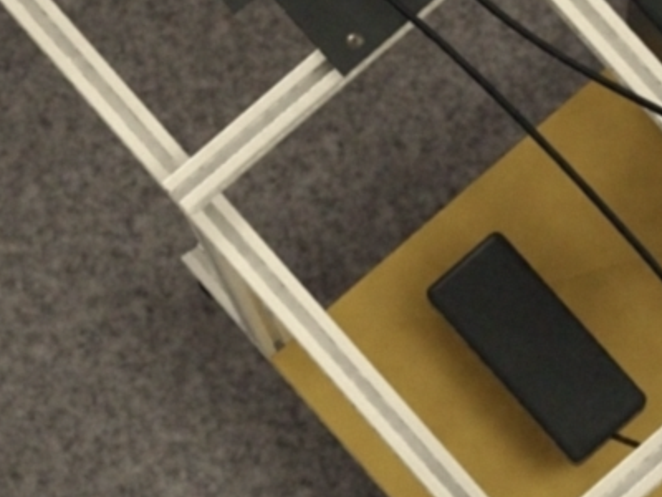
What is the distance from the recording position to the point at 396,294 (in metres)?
2.739

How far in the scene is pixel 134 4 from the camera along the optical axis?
286.5cm

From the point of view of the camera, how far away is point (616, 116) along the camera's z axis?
2.749 meters

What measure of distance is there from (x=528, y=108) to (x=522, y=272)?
0.574 feet

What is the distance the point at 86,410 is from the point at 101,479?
0.045 m

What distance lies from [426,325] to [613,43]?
19.76 inches

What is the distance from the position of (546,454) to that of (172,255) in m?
0.287

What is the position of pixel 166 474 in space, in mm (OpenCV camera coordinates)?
(-104, 142, 2818)

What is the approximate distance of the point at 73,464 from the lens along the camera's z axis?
2823 millimetres

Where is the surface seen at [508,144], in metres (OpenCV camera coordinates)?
(0.113, -0.066, 2.839)

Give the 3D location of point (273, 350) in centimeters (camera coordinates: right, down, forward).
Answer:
(-3.5, 6.2, 273.0)

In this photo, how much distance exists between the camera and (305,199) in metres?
2.840

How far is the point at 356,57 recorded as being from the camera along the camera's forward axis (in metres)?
2.240

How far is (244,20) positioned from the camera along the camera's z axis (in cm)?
286.0

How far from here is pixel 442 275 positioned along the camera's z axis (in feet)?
8.877

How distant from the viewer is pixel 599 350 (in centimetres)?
269.2
